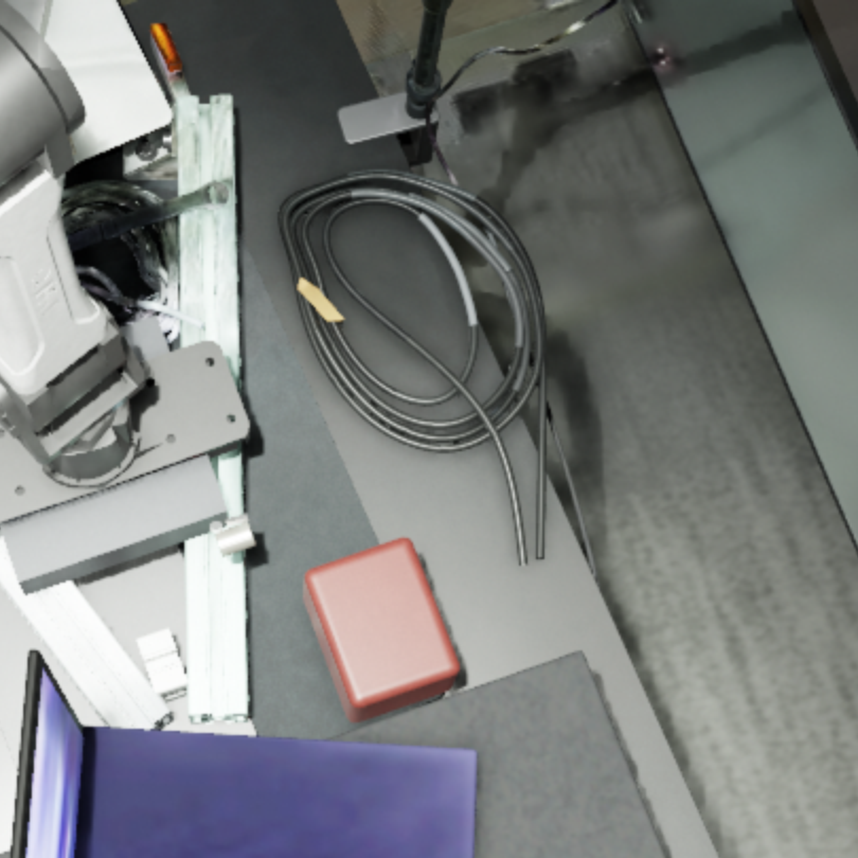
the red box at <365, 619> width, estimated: 0.3 ft.
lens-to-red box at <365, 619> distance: 3.9 ft.
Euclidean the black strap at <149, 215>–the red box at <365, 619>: 1.1 ft.
